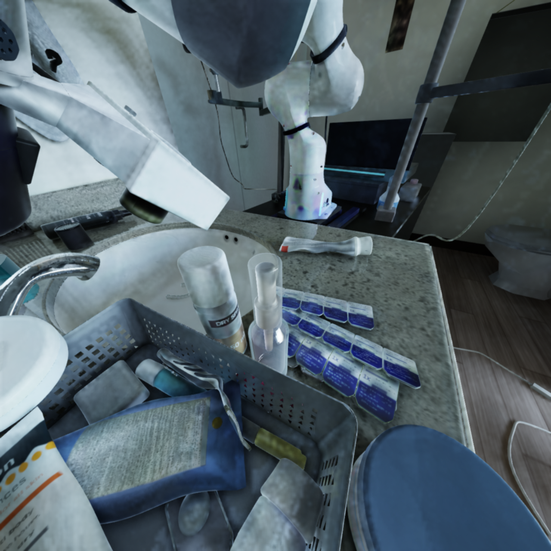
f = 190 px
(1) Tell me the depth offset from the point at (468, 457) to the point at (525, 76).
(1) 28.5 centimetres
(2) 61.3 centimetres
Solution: (1) 28.5 centimetres
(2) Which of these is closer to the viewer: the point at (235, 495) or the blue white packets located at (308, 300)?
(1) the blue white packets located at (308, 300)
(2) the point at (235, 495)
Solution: (2) the point at (235, 495)
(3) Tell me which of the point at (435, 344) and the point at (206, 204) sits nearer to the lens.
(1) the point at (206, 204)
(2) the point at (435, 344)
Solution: (1) the point at (206, 204)
